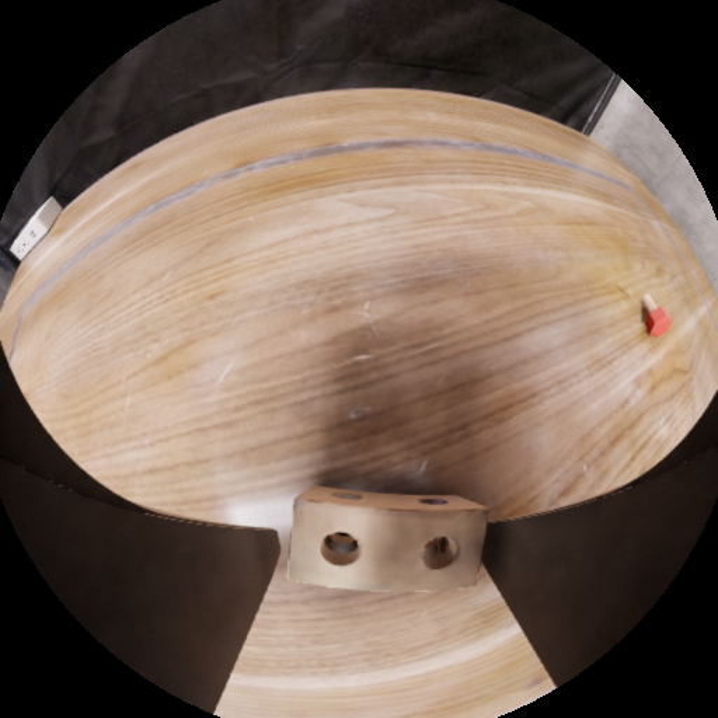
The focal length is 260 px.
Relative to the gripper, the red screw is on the right.
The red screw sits eleven centimetres from the camera.
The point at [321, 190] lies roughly twenty centimetres from the fingertips.
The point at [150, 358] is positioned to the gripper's left.
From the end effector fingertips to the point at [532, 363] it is eleven centimetres.
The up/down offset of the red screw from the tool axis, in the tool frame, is nine centimetres up.
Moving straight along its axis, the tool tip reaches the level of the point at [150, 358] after four centimetres.
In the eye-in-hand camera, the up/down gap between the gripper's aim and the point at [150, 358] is six centimetres up.
